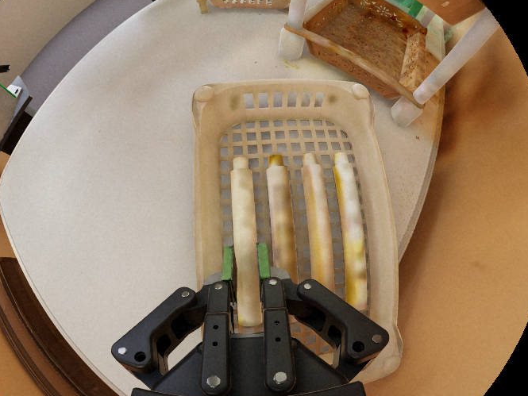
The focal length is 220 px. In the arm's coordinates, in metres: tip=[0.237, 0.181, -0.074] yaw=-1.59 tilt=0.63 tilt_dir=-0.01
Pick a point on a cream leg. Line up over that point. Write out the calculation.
Cream leg: pixel (321, 235)
Where the gripper would land: (246, 255)
Error right in the image ≈ 0.062 m
Error up in the image ≈ 0.010 m
Image right, in the arm's axes = (cos(yaw), sin(yaw)) = (cos(-1.59), sin(-1.59)) = (-0.019, -1.000)
Image up, in the arm's axes = (-sin(yaw), cos(yaw)) = (1.000, -0.019)
Move = error right · image right + error up · image up = 0.062 · (-0.019, -1.000) + 0.010 · (1.000, -0.019) = (0.009, -0.062) m
Goal = tip + move = (0.237, 0.181) + (0.009, -0.062) = (0.246, 0.119) m
Distance to move = √(0.009² + (-0.062)²) = 0.063 m
Lined up to begin with (within 0.02 m)? 0.063 ≥ 0.02, so no
